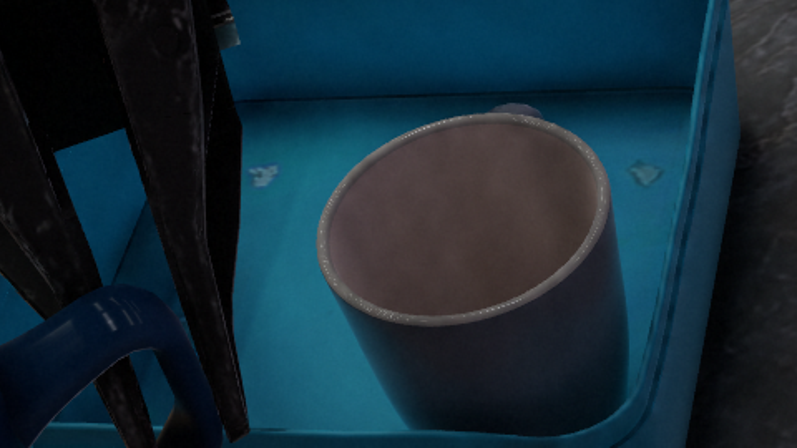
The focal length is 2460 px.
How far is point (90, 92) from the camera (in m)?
0.513
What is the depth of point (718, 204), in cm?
66.1
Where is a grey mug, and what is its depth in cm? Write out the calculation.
Position in the image: (442, 221)
Opposite edges: (335, 297), (619, 257)
Size in pixels = √((619 - 335)² + (297 - 257)²) = 287 px
Real size ≈ 6.6 cm
Depth = focal length × real size / size in pixels = 2460 × 6.6 / 287 = 56.6 cm
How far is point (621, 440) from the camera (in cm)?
56.0
